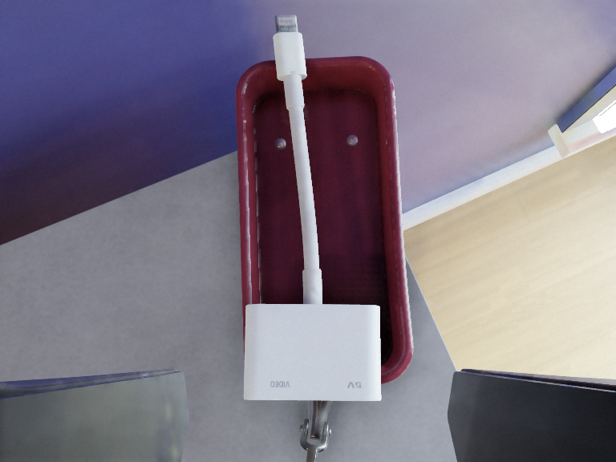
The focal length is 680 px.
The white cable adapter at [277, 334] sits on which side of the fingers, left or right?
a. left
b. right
a. left
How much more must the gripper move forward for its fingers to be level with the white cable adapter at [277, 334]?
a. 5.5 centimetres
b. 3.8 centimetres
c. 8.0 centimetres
a. 5.5 centimetres
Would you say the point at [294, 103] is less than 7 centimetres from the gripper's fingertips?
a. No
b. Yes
a. No
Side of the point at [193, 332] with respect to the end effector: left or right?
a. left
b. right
a. left
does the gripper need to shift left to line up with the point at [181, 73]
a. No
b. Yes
b. Yes
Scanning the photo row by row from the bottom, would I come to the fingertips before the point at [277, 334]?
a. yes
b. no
a. yes
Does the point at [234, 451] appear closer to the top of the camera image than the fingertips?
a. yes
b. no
b. no
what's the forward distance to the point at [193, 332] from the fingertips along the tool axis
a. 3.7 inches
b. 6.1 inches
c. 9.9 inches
a. 3.7 inches
